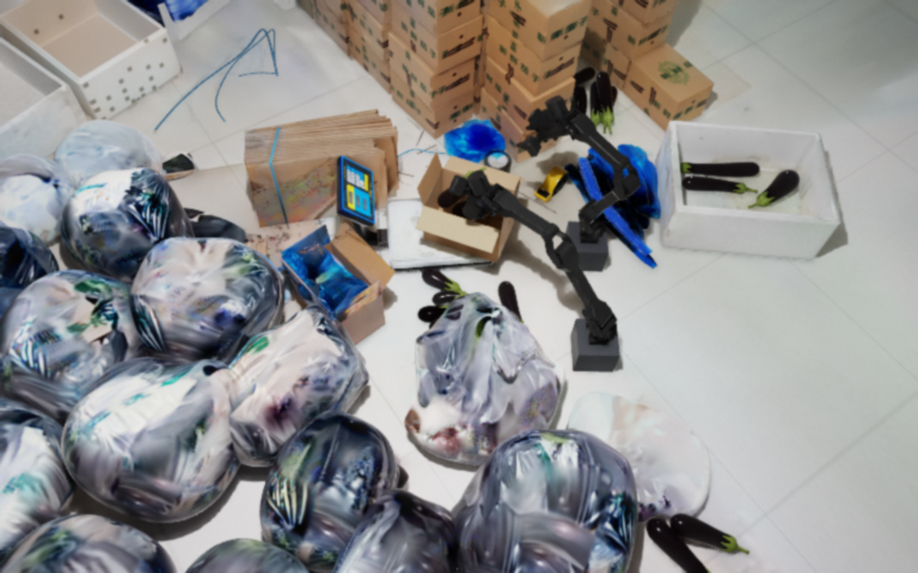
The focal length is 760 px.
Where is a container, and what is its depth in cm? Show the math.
Position in the image: (328, 263)
Opposite edges: (300, 241), (383, 324)
Apparent span = sqrt((383 - 300)^2 + (324 - 241)^2) = 117 px
Real span ≈ 41.4 cm
Depth = focal length * real span / apparent span = 760 * 41.4 / 117 = 268.9 cm
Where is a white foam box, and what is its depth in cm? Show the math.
Position in the image: (757, 226)
Opposite edges: (742, 254), (752, 126)
Apparent span = sqrt((752 - 742)^2 + (254 - 126)^2) = 128 px
Real span ≈ 50.7 cm
Depth = focal length * real span / apparent span = 760 * 50.7 / 128 = 301.0 cm
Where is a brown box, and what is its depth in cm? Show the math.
Position in the image: (650, 82)
Opposite edges: (636, 58), (698, 115)
Apparent span = sqrt((698 - 636)^2 + (115 - 58)^2) = 84 px
Real span ≈ 36.8 cm
Depth = focal length * real span / apparent span = 760 * 36.8 / 84 = 333.0 cm
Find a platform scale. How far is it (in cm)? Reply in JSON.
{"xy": [402, 256], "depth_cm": 277.9}
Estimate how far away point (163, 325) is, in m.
2.31
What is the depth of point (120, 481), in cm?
205.6
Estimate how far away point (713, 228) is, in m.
2.81
